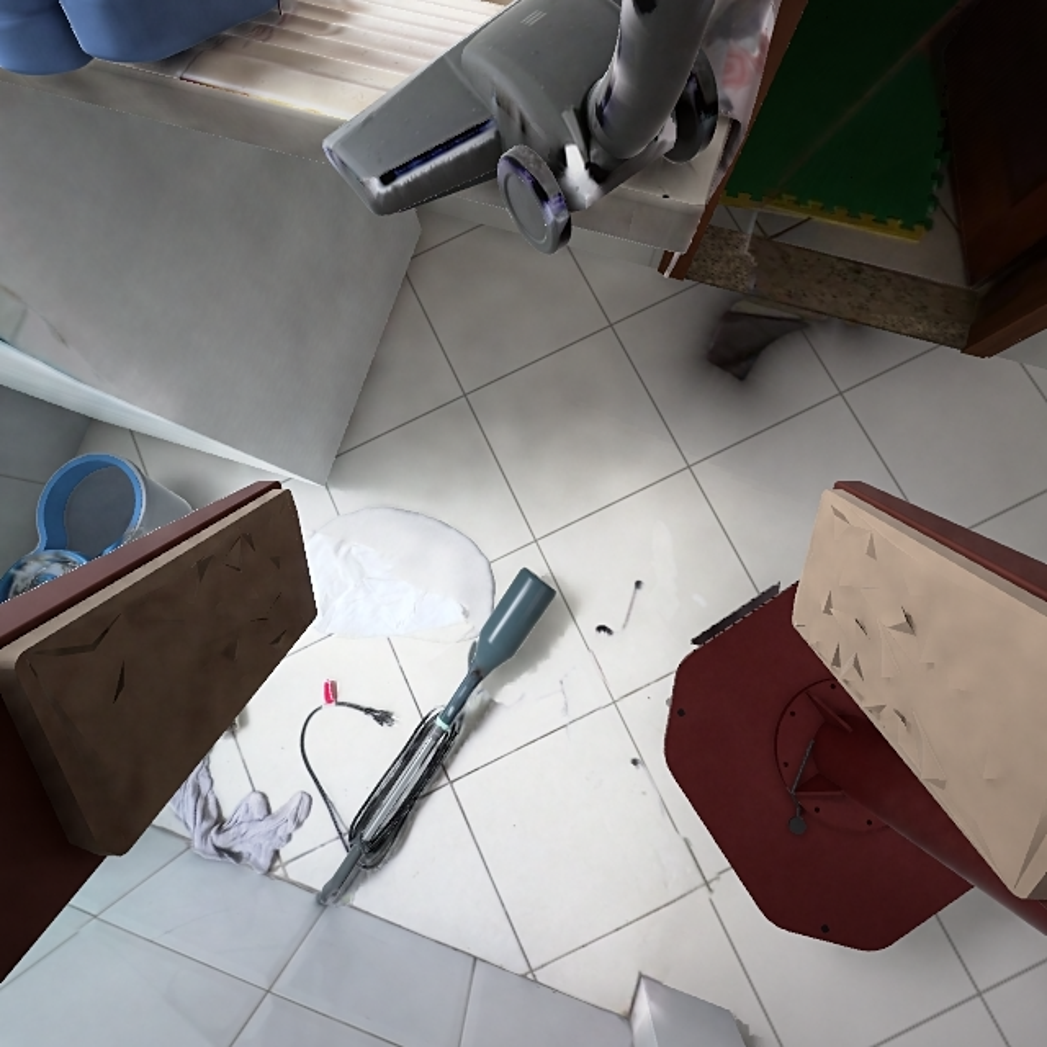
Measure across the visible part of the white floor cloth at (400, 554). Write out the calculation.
Physical size ~ 30.7 cm
Endpoints: (397, 636), (403, 509)
Size in the image = sqrt((403 - 397)**2 + (636 - 509)**2) = 127 px
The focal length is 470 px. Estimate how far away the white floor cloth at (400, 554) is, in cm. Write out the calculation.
Distance from the camera = focal length * physical size / size in the image = 470 * 30.7 / 127 = 113.6 cm
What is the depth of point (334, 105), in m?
0.319
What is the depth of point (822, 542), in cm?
6.4
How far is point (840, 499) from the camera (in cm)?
6.1
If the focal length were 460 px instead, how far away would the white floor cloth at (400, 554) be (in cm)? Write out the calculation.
Distance from the camera = focal length * physical size / size in the image = 460 * 30.7 / 127 = 111.2 cm
